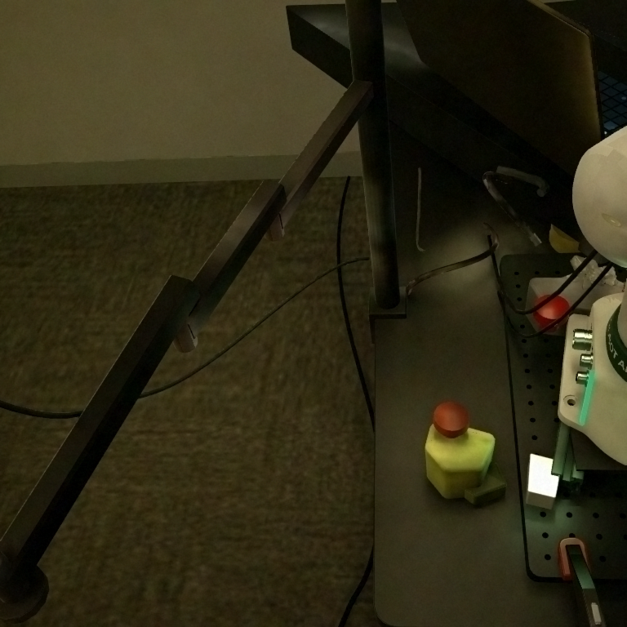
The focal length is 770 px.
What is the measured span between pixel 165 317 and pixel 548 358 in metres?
0.556

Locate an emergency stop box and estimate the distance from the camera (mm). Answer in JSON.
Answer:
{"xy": [458, 463], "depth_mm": 792}

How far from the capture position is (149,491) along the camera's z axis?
191.6 centimetres

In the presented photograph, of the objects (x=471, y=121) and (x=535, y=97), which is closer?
(x=535, y=97)

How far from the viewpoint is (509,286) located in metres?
1.008

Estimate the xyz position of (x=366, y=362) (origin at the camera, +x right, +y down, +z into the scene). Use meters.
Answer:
(0.146, 0.133, 2.110)

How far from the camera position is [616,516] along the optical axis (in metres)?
0.784

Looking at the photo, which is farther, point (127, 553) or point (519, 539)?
point (127, 553)

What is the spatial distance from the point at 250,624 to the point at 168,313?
1320 millimetres

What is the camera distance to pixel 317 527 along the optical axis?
1.796 metres

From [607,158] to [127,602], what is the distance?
60.78 inches

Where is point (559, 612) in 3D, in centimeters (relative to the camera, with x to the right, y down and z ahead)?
(23.7, 28.8, 74.2)

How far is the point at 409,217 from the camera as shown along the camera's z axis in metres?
1.140

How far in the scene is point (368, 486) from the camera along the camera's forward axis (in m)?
1.853

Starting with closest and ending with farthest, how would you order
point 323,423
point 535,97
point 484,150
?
1. point 535,97
2. point 484,150
3. point 323,423

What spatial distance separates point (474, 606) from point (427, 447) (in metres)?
0.160

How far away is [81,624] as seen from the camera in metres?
1.707

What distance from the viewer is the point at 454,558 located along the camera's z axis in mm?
790
